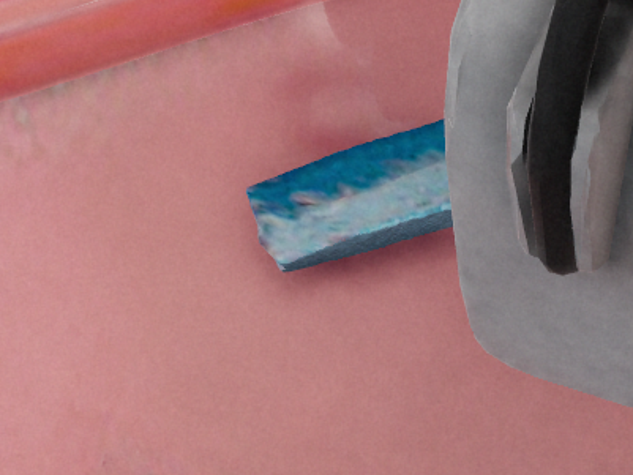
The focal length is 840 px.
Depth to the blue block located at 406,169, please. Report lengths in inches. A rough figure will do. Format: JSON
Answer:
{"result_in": 8}
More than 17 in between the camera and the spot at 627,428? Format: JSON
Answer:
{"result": false}
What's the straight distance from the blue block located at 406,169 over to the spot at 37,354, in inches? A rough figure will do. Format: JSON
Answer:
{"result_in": 4}
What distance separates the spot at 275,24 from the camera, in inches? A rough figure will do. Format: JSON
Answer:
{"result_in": 9}
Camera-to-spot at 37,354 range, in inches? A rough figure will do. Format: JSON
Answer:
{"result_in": 8}
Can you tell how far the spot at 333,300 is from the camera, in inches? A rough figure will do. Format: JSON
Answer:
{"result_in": 8}
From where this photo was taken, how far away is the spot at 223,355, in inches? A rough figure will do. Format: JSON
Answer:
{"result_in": 8}
